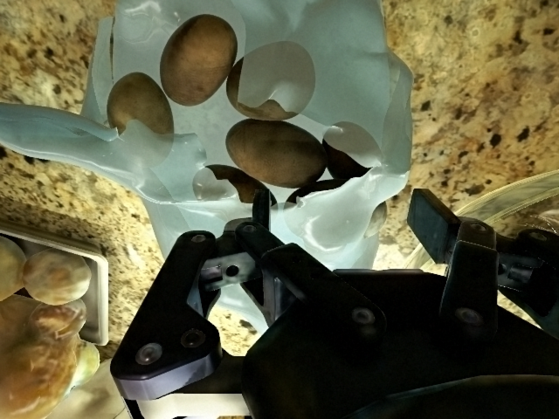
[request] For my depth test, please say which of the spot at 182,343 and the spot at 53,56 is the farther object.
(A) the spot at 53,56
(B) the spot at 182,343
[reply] (A)
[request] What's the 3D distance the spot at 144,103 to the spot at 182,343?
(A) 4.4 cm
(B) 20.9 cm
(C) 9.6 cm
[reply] (B)
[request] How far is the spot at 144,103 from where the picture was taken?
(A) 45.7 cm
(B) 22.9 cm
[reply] (B)
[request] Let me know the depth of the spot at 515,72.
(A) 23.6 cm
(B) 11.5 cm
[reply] (A)
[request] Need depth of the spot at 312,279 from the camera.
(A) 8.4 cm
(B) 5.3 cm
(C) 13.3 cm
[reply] (A)
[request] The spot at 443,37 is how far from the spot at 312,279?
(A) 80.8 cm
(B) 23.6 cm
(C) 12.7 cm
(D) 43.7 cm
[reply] (B)
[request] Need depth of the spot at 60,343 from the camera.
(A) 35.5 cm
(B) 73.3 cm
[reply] (A)
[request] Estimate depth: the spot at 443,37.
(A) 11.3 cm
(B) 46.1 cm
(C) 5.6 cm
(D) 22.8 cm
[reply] (D)
